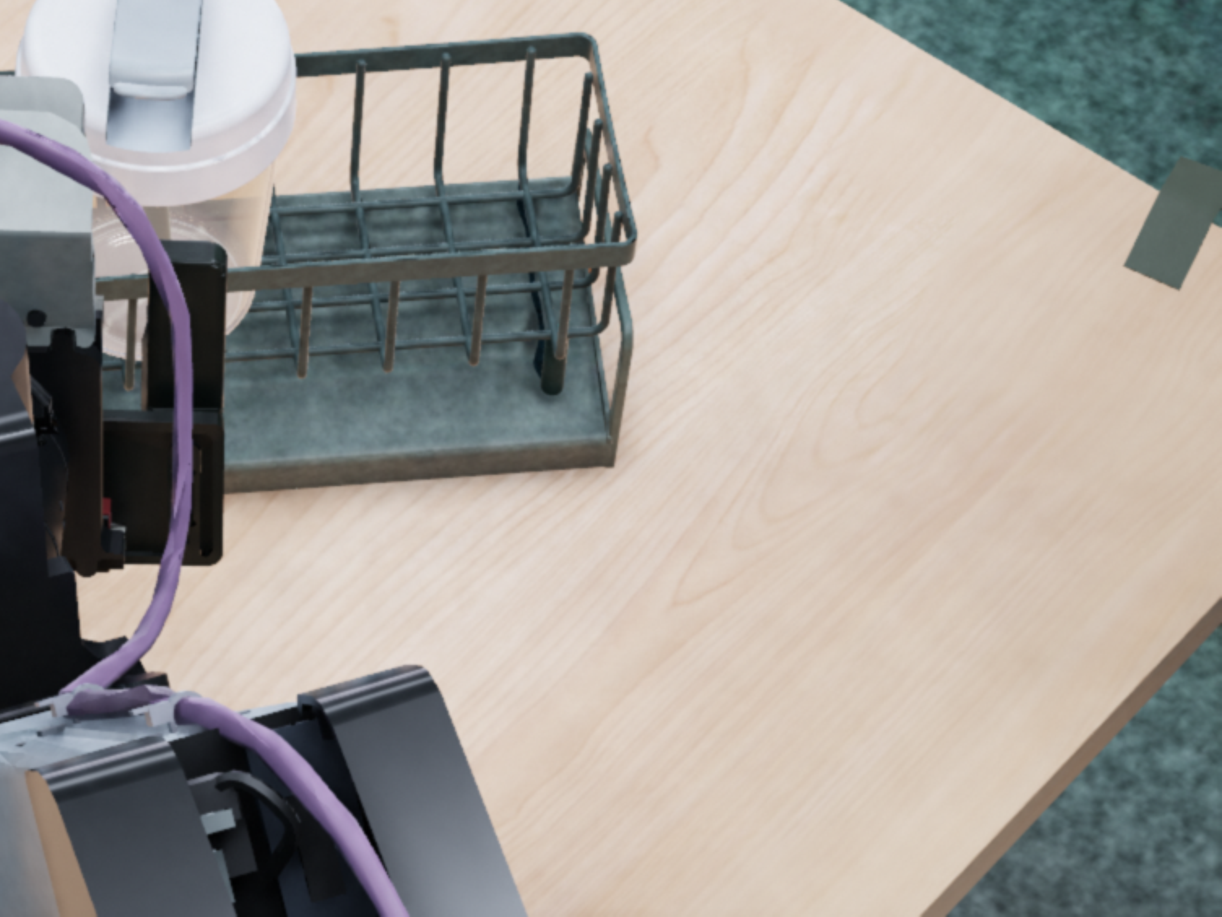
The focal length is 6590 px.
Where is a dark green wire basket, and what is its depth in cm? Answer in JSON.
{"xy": [371, 322], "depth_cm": 207.4}
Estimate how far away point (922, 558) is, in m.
2.058
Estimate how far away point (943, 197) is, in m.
2.159
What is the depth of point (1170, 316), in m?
2.130
